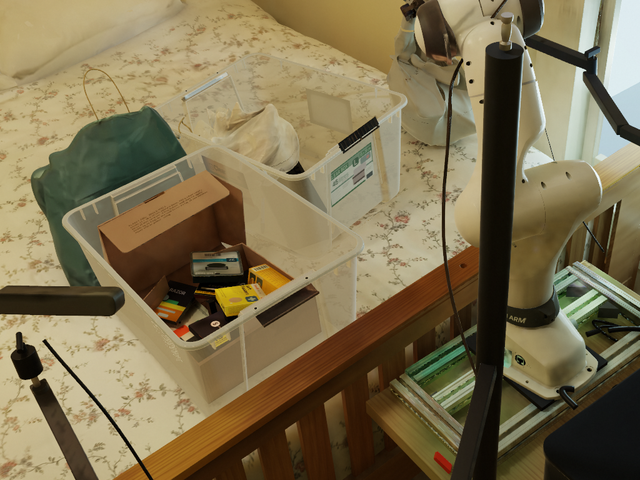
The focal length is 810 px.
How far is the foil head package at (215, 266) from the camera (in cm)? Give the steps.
Actual size ≈ 10.8 cm
Edge pixels: (190, 267), (242, 265)
Size in the image = sqrt((242 - 190)^2 + (267 - 265)^2) = 52 px
Depth = focal length * actual size / size in the image = 810 * 10.8 / 52 = 168.2 cm
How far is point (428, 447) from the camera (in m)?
1.443
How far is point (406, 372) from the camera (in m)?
1.537
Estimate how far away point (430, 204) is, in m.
1.925
